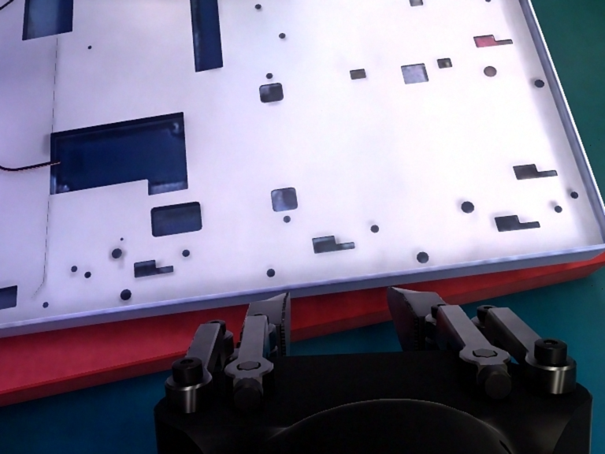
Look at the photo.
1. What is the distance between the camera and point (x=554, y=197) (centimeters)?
27.8 centimeters.
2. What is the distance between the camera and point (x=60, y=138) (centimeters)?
31.9 centimeters.
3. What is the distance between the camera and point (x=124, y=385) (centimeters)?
32.1 centimeters.
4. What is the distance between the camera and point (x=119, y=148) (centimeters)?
31.3 centimeters.
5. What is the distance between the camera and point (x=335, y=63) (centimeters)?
31.4 centimeters.
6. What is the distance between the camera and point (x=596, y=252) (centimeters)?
26.6 centimeters.
